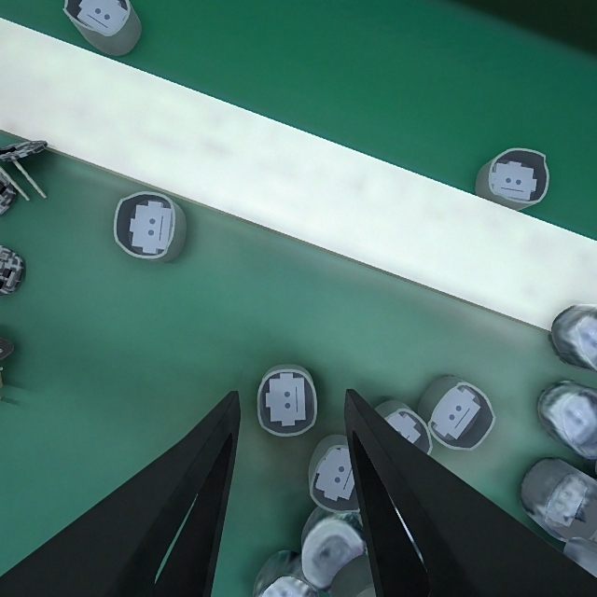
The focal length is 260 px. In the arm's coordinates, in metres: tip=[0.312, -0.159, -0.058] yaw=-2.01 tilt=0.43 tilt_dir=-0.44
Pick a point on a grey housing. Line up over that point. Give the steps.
Grey housing: pixel (146, 224)
Where the gripper would land: (292, 393)
Error right in the picture ≈ -0.063 m
Error up in the picture ≈ 0.075 m
Picture right, in the arm's axes = (cos(yaw), sin(yaw)) = (cos(-2.01), sin(-2.01)) = (-0.425, -0.905)
Picture up, in the arm's axes = (-sin(yaw), cos(yaw)) = (0.905, -0.425)
Move = error right × picture right + error up × picture up = -0.063 × (-0.425, -0.905) + 0.075 × (0.905, -0.425) = (0.095, 0.025) m
New position = tip + move = (0.312, -0.159) + (0.095, 0.025) = (0.407, -0.134) m
Distance to move = √(0.095² + 0.025²) = 0.098 m
Lined up to begin with (within 0.02 m)? 0.098 ≥ 0.02, so no
